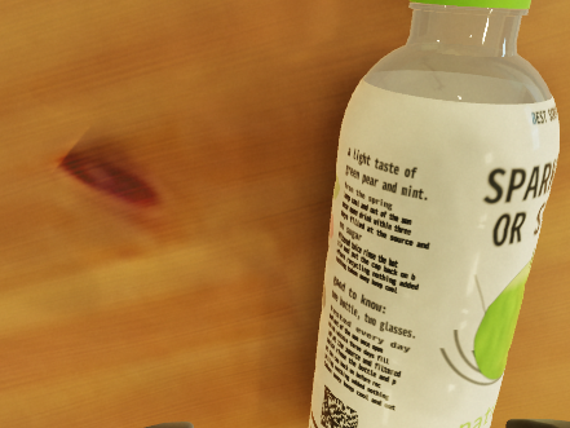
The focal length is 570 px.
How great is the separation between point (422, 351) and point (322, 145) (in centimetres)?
7.7

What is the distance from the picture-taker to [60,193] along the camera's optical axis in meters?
0.20

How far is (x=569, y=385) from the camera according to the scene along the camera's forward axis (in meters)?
0.26

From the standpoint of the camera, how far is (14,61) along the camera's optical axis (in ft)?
0.59

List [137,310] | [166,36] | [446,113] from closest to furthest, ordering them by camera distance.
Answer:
[446,113] → [166,36] → [137,310]

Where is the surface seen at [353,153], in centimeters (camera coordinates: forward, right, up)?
(16.1, 1.9, 1.7)

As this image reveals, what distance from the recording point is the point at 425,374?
0.17m

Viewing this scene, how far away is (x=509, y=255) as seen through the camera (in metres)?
0.16

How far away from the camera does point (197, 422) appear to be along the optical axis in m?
0.24

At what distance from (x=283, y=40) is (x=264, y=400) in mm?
147

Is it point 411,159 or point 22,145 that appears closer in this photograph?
point 411,159

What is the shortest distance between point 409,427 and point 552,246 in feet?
0.32

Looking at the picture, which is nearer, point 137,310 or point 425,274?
point 425,274

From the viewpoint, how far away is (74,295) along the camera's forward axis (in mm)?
216

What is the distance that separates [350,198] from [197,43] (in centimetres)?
7.2

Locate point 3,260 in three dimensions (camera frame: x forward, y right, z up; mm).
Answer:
(208, -105, -17)

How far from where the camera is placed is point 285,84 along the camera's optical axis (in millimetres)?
192
